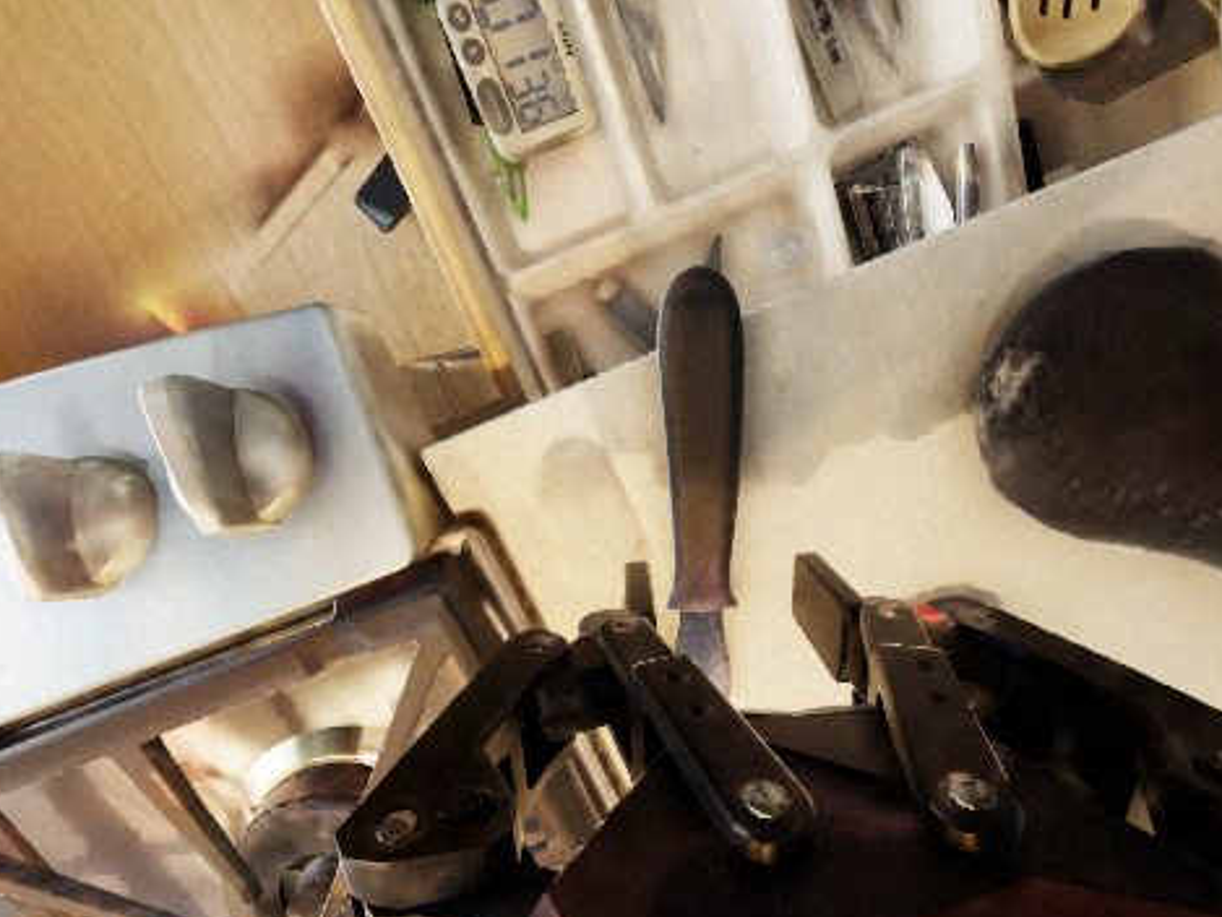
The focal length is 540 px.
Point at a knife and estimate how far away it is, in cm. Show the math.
Position in the image: (699, 371)
Endpoints: (670, 483), (739, 483)
Size in the image = 739 - 670 = 69 px
Real size ≈ 2.7 cm
Distance = focal length × real size / size in the image = 540 × 2.7 / 69 = 21.1 cm
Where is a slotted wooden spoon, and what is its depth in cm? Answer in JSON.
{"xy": [1079, 40], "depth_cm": 26.3}
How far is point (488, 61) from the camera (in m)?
0.288
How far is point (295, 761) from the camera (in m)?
0.289
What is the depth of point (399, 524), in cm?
19.9
